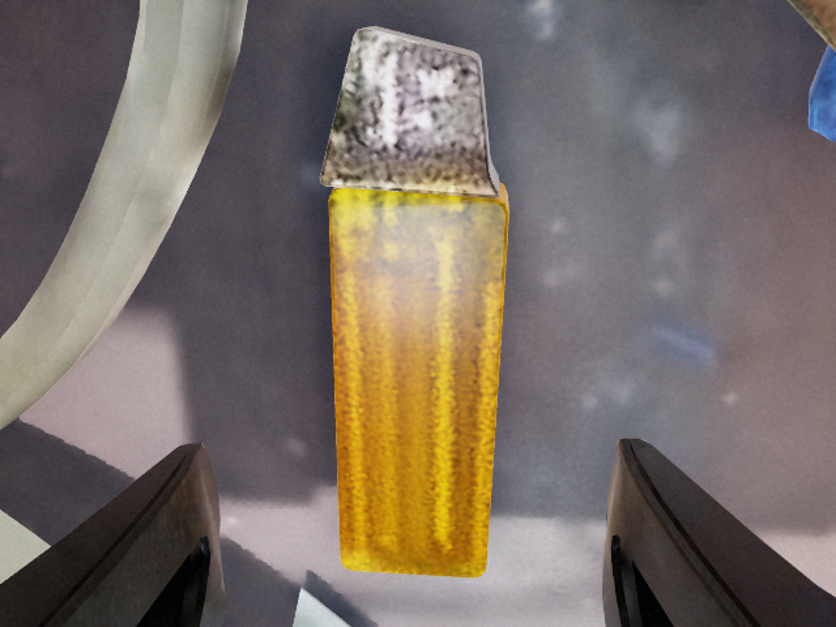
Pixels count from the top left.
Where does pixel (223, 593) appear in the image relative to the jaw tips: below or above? Below.
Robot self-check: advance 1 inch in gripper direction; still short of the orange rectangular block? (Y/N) N.
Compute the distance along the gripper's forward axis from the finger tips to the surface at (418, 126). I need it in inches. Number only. 0.7
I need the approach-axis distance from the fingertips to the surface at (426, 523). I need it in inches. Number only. 0.3
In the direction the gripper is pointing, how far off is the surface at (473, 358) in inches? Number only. 0.5
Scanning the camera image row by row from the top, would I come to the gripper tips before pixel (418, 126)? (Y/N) N.
